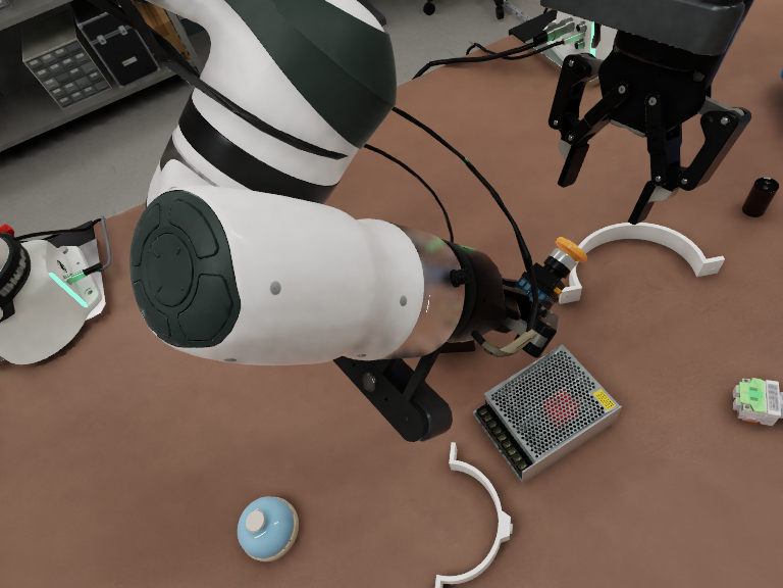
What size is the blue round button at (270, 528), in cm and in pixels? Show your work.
True span ~ 6.4 cm
Endpoints: (237, 528), (298, 528)
Span in the image = 298 - 237 = 61 px
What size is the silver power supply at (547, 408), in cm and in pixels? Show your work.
True span ~ 13.0 cm
Endpoints: (494, 444), (594, 377)
Span in the image = sqrt((594 - 494)**2 + (444 - 377)**2) = 120 px
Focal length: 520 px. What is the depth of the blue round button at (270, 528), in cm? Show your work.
Distance from the camera = focal length * true span / span in the image = 520 * 6.4 / 61 = 54.6 cm
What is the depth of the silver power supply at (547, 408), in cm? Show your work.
Distance from the camera = focal length * true span / span in the image = 520 * 13.0 / 120 = 56.3 cm
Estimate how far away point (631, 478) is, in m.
0.537
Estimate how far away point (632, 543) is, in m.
0.505
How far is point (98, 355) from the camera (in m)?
0.767
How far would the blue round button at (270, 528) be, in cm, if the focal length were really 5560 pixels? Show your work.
Distance from the camera = focal length * true span / span in the image = 5560 * 6.4 / 61 = 583.3 cm
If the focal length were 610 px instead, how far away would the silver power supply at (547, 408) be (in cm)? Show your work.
Distance from the camera = focal length * true span / span in the image = 610 * 13.0 / 120 = 66.1 cm
